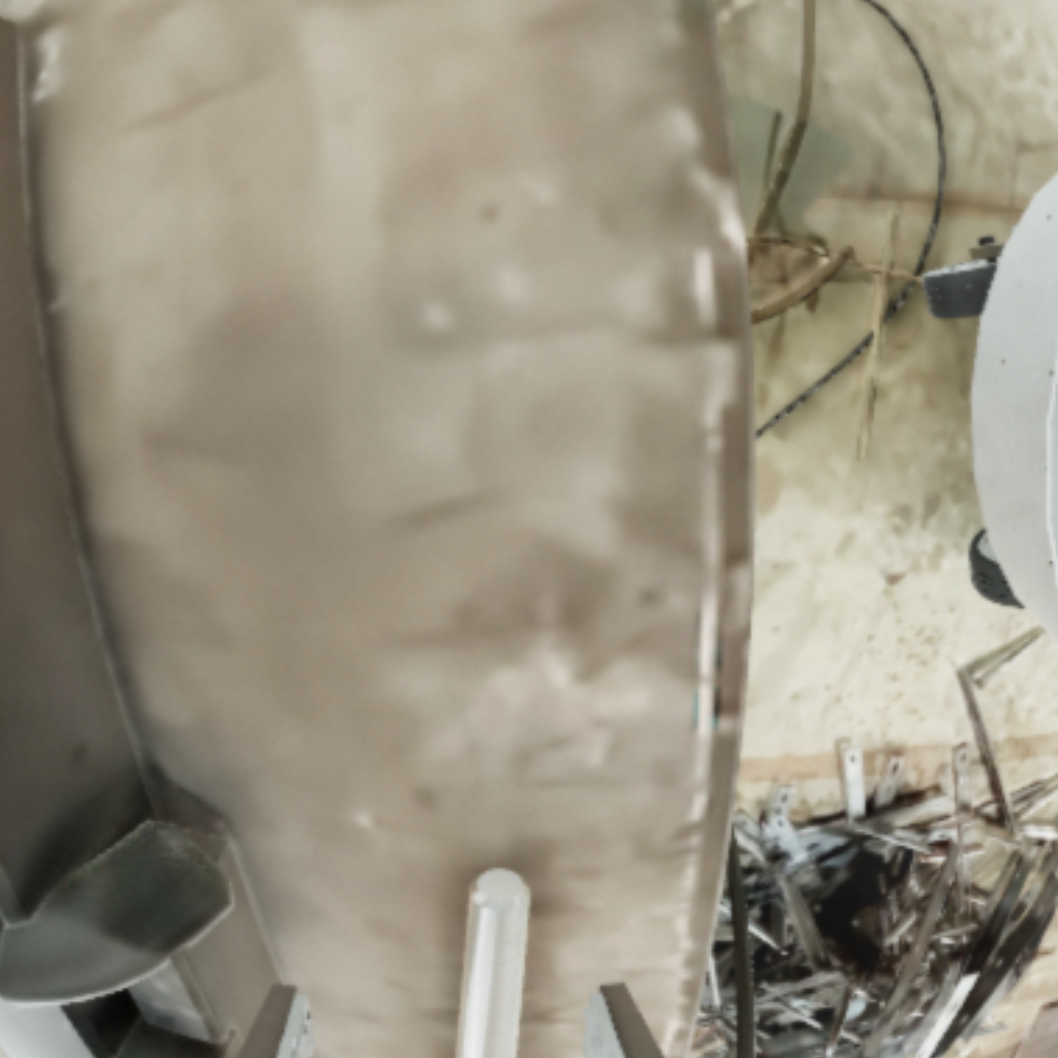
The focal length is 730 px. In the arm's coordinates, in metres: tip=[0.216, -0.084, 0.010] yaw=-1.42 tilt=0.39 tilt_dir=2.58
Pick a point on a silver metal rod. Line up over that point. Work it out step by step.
Silver metal rod: at (484, 942)
Going straight down, the gripper lands at: (472, 956)
Offset right in the image ≈ 0.002 m
Offset up in the image ≈ 0.007 m
Image right, in the arm's axes = (cos(yaw), sin(yaw)) = (cos(-1.42), sin(-1.42)) = (0.150, -0.989)
Image up, in the arm's axes = (-sin(yaw), cos(yaw)) = (0.989, 0.150)
Move = offset right · image right + offset up · image up = 0.002 · (0.150, -0.989) + 0.007 · (0.989, 0.150) = (0.007, -0.001) m
New position = tip + move = (0.216, -0.084) + (0.007, -0.001) = (0.223, -0.085) m
Length of the move = √(0.007² + (-0.001)²) = 0.007 m
Lined up before the move (within 0.02 m)? 0.007 < 0.02, so yes
